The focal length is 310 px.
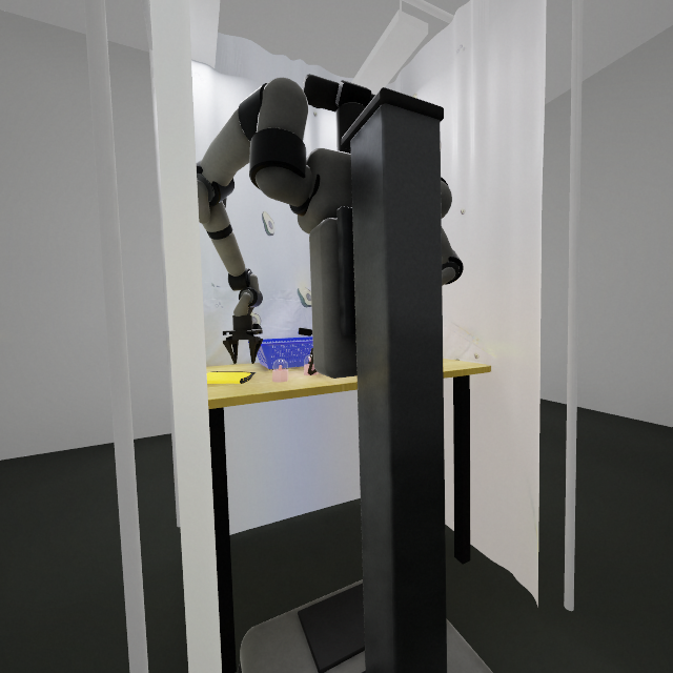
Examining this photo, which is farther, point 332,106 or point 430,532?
point 332,106

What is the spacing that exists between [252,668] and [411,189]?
975 millimetres

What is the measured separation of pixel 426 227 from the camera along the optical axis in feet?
1.481

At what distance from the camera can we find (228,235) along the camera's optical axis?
0.802 meters

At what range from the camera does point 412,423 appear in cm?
45.4

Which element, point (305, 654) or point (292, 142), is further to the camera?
point (305, 654)

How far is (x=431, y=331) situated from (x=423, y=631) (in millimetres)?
461

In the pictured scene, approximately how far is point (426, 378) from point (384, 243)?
0.671 ft

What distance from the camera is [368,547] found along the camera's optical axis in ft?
1.691

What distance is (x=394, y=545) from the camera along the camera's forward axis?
17.70 inches

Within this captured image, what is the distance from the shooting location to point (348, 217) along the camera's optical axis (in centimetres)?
52.9

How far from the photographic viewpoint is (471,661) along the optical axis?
650mm

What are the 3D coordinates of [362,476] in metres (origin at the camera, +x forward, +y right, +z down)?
(0.523, 0.043, 0.236)

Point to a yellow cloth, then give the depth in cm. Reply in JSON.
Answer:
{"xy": [229, 379], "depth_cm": 88.8}

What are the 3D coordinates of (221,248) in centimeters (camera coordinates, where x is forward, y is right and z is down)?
(81.8, -30.3, -23.1)

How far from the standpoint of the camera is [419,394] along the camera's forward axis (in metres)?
0.457

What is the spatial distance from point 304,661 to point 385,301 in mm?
786

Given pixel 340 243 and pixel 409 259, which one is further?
pixel 340 243
